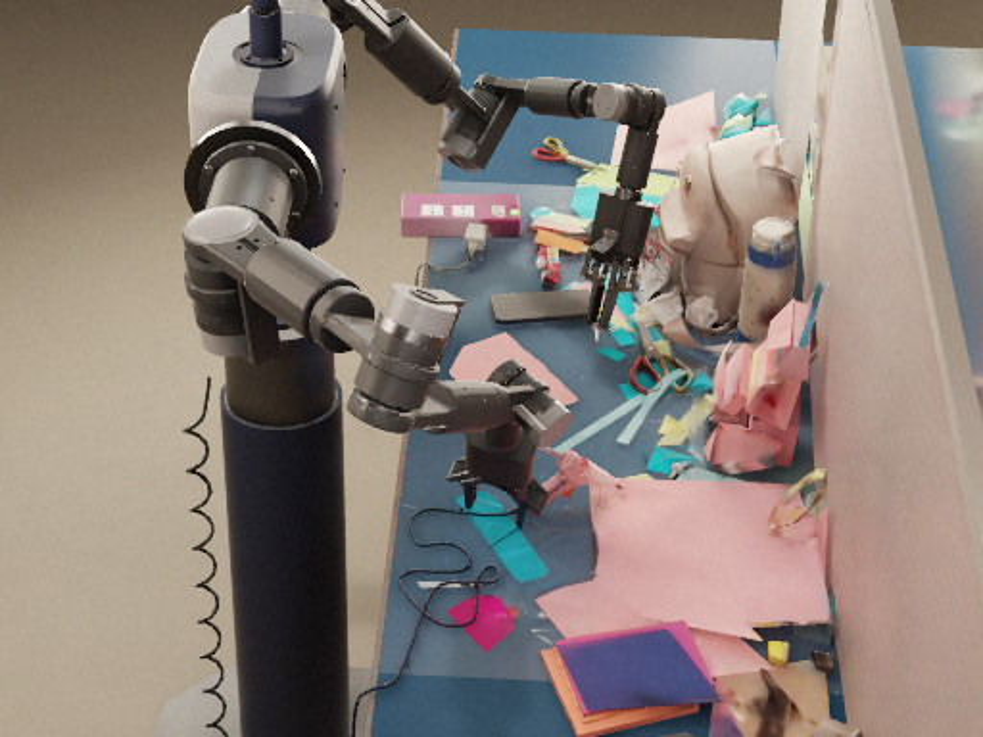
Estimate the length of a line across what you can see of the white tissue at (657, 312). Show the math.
Actual size ≈ 7.3 cm
Endpoints: (641, 322), (681, 299)
Size in pixels = √((681 − 641)² + (322 − 299)²) = 46 px
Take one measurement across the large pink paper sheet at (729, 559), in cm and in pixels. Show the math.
Actual size ≈ 30.0 cm
Endpoints: (597, 556), (821, 562)
Size in pixels = √((821 − 597)² + (562 − 556)²) = 224 px
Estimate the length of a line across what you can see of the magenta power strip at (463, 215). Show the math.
Actual size ≈ 19.9 cm
Endpoints: (401, 215), (520, 215)
Size in pixels = 520 − 401 = 119 px
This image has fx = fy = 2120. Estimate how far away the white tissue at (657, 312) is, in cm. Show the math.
Distance from the camera = focal length × actual size ÷ size in pixels = 2120 × 7.3 ÷ 46 = 336.4 cm
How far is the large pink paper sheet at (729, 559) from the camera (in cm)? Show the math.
Distance from the camera = focal length × actual size ÷ size in pixels = 2120 × 30.0 ÷ 224 = 283.9 cm
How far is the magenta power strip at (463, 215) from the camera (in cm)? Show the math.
Distance from the camera = focal length × actual size ÷ size in pixels = 2120 × 19.9 ÷ 119 = 354.5 cm
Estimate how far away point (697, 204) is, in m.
3.333
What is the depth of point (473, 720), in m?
2.611
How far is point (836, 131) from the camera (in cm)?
306.2
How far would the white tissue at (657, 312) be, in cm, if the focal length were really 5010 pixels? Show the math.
Distance from the camera = focal length × actual size ÷ size in pixels = 5010 × 7.3 ÷ 46 = 795.1 cm
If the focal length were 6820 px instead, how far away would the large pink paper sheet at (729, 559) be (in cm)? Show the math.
Distance from the camera = focal length × actual size ÷ size in pixels = 6820 × 30.0 ÷ 224 = 913.4 cm
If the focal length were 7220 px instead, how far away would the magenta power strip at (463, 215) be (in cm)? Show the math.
Distance from the camera = focal length × actual size ÷ size in pixels = 7220 × 19.9 ÷ 119 = 1207.4 cm
